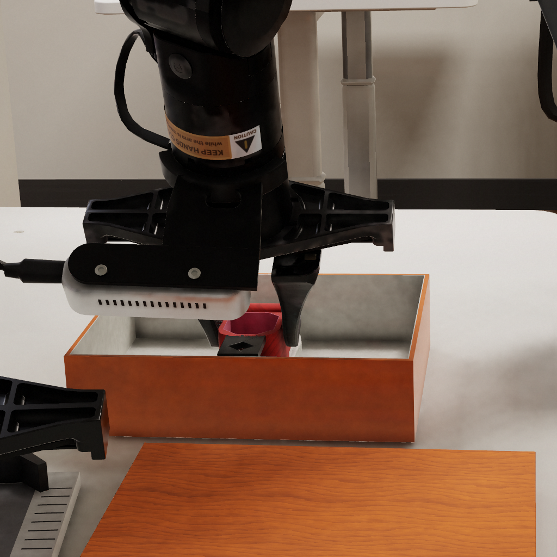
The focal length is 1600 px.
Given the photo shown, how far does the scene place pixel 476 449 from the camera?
82.9 cm

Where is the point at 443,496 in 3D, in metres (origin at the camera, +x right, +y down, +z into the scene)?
(0.075, 0.100, 0.730)

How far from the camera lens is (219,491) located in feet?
2.447

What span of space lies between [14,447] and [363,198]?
0.979ft

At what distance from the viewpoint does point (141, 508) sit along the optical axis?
732 millimetres

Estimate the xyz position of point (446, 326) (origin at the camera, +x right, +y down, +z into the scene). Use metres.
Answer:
(0.106, 0.030, 1.010)

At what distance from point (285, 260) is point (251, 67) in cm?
12.8

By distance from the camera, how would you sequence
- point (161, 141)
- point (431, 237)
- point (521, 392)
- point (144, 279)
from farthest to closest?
point (431, 237)
point (521, 392)
point (161, 141)
point (144, 279)

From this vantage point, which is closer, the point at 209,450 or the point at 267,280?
the point at 209,450

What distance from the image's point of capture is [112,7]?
8.194ft

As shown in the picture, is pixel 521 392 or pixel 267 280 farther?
pixel 267 280

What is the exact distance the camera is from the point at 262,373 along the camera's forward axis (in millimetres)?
839

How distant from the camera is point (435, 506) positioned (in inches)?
28.39

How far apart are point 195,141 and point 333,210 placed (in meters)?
0.096

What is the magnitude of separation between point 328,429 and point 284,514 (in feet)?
0.421

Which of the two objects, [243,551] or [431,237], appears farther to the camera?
[431,237]

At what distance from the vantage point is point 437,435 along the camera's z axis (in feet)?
2.781

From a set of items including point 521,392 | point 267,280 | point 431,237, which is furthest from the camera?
point 431,237

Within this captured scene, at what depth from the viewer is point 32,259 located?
0.775m

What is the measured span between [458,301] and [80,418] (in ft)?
1.609

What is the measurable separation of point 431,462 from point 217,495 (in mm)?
105

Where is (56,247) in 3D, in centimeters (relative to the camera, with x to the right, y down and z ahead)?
(-16.8, -2.4, 121.4)

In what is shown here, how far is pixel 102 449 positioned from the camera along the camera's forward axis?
0.612m
